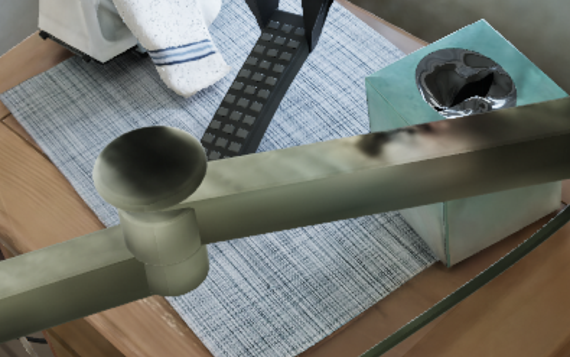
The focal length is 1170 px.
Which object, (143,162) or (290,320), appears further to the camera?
(290,320)

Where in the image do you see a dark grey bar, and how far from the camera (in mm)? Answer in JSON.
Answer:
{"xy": [264, 62], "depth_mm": 1054}

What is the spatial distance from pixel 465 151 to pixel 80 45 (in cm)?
77.8

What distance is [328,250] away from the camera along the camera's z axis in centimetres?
98.3

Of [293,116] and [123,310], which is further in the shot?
[293,116]

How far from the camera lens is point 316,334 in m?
0.927

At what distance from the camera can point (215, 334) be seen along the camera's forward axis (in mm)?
937

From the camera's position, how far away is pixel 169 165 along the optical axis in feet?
1.309

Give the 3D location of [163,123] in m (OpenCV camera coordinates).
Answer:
(-0.115, -0.052, 1.111)

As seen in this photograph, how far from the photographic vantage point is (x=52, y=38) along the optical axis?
1.171 m

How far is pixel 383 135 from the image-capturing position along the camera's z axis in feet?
1.386

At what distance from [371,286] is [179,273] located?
54.2 cm

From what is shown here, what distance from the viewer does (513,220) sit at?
3.138 feet

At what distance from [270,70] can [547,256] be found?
291 mm

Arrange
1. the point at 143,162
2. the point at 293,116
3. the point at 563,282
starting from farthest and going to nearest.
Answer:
1. the point at 293,116
2. the point at 563,282
3. the point at 143,162

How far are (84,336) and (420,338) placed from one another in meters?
0.422

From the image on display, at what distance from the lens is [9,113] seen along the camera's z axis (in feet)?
3.773

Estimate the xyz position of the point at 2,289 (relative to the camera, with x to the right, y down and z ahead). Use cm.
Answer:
(-10.2, 4.0, 41.4)
